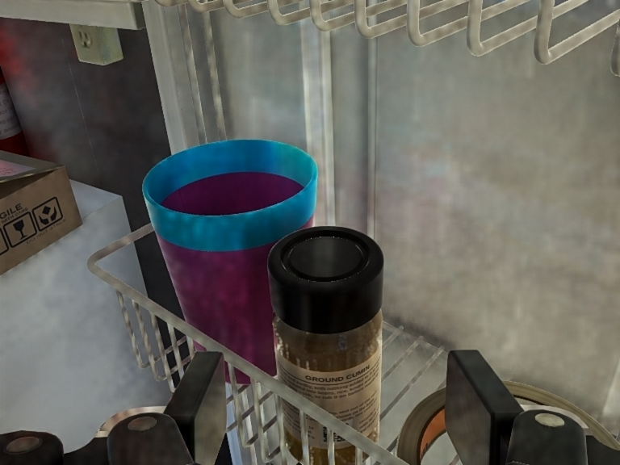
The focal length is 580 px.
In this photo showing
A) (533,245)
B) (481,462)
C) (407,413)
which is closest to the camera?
(481,462)

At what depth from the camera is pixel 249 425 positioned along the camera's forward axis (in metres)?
0.472

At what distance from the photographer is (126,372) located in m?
1.237

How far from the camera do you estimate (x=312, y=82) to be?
0.304m

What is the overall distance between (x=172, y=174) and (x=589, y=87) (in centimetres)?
18.7

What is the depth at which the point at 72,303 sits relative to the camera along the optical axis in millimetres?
1070

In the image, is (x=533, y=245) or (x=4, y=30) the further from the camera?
(x=4, y=30)

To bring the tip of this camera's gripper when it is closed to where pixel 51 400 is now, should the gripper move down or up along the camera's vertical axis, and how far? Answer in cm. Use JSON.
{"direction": "down", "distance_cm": 27.6}

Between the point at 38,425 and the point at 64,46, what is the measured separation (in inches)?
27.13

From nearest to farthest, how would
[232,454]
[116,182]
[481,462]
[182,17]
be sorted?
[481,462], [182,17], [232,454], [116,182]

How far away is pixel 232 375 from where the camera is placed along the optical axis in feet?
0.786

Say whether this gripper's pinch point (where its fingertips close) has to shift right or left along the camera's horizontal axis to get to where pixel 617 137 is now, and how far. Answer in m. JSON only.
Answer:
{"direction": "right", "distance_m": 0.109}

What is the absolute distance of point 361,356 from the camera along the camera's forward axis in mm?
217

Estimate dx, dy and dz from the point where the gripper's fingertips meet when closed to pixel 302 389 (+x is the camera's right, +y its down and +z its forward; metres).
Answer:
(-0.009, 0.022, 0.073)

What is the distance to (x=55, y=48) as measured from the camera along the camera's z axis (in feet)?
3.320

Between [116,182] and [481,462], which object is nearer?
[481,462]

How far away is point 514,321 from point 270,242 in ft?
0.433

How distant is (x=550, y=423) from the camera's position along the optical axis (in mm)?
100

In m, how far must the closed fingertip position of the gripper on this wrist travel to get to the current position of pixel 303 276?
0.060

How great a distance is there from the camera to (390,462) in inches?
7.27

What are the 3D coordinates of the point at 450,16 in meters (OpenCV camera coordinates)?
(0.058, -0.089, 0.238)

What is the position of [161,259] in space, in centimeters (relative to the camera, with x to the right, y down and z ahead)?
(-29.4, 5.4, 114.3)

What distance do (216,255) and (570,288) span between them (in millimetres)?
157

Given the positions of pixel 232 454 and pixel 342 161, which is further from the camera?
pixel 232 454

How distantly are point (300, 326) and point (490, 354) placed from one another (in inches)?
5.61

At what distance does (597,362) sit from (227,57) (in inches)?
9.91

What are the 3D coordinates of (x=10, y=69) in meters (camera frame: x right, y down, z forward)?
(-0.585, -0.317, 1.123)
